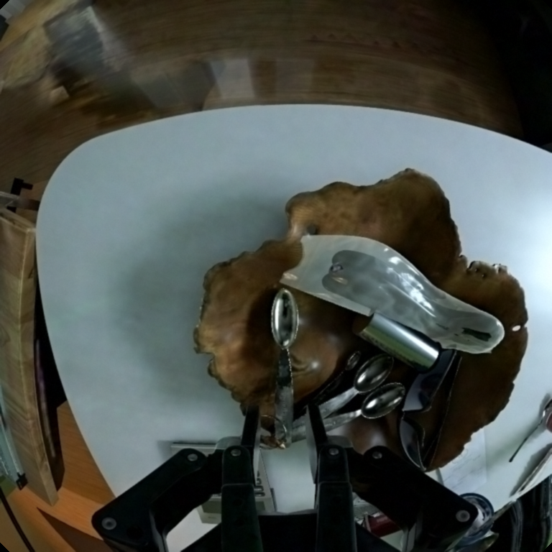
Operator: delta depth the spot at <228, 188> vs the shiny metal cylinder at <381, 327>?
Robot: about 2.9 cm
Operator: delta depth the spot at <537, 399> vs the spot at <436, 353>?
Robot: about 5.5 cm
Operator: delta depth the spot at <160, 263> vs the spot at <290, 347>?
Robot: about 3.0 cm
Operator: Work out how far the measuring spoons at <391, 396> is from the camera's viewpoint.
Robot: about 21.8 cm
